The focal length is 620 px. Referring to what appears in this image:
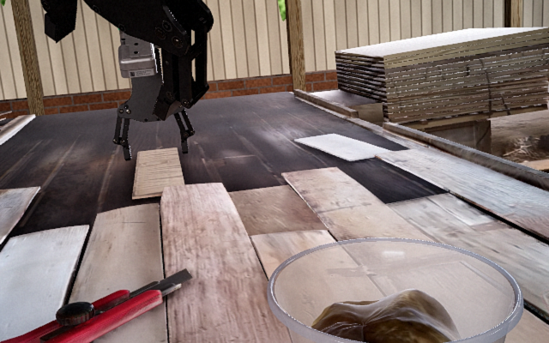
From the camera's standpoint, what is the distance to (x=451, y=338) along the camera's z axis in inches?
11.80

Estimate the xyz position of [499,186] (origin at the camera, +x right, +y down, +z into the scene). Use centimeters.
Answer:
(23.1, 1.5, 63.6)

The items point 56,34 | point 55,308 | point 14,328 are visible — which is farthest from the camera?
point 55,308

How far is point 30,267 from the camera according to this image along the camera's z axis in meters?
0.526

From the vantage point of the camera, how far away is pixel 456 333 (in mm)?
320

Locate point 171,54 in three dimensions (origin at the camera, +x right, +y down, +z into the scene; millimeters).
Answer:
(-53, -60, 319)

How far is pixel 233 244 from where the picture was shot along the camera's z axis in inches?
20.89

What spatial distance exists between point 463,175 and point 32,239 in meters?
0.459

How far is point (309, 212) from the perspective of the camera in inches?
24.56

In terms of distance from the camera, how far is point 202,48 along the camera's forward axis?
1.073 ft

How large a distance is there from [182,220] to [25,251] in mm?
145

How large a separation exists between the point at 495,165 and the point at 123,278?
0.443 m

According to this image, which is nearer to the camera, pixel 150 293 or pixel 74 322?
pixel 74 322

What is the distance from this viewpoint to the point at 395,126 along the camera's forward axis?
98.7 centimetres

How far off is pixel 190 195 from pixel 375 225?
0.698ft

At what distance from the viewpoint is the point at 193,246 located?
52.9 cm

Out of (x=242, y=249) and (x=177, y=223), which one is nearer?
(x=242, y=249)
